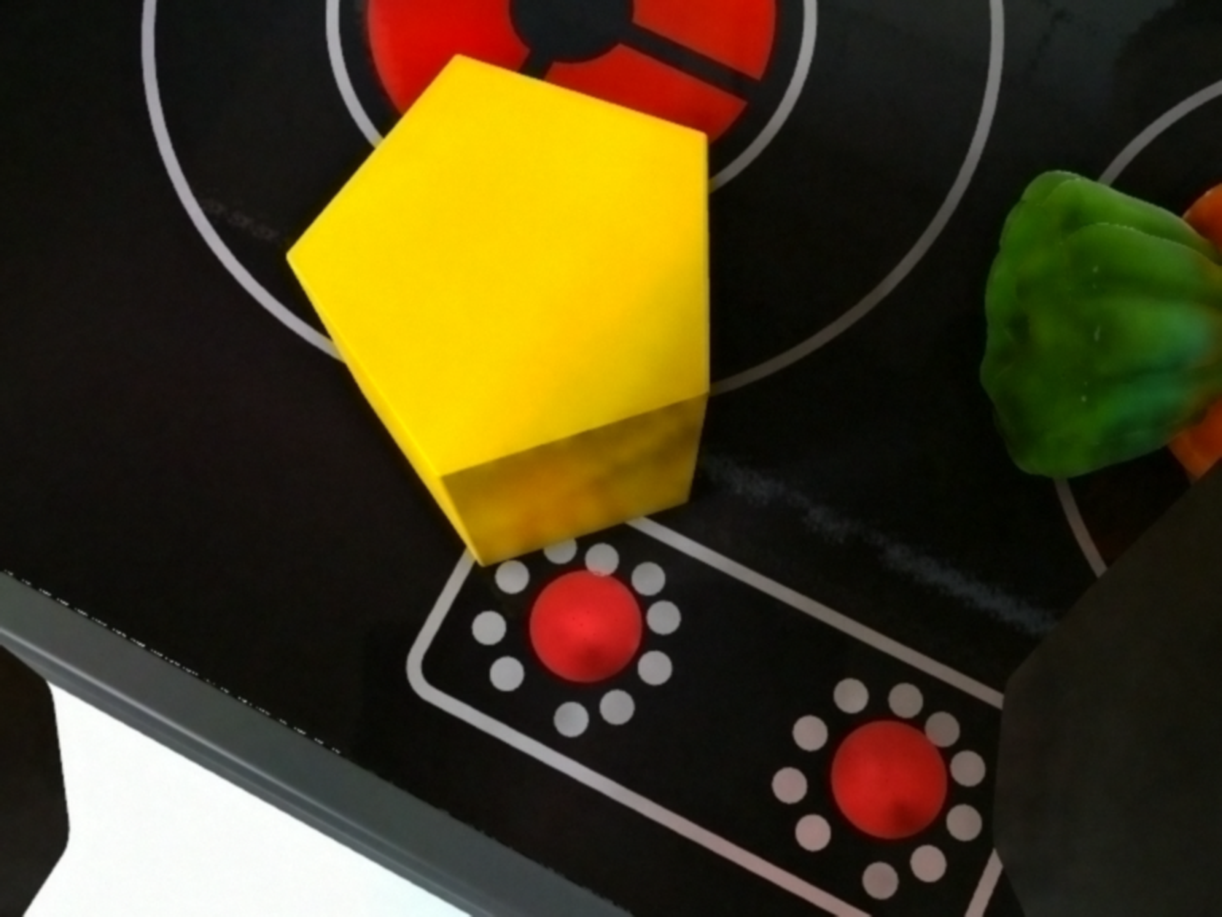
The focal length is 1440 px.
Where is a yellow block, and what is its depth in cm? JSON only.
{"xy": [524, 381], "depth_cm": 12.5}
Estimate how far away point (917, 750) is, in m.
0.156
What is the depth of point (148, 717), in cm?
15.8
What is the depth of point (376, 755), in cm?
15.6
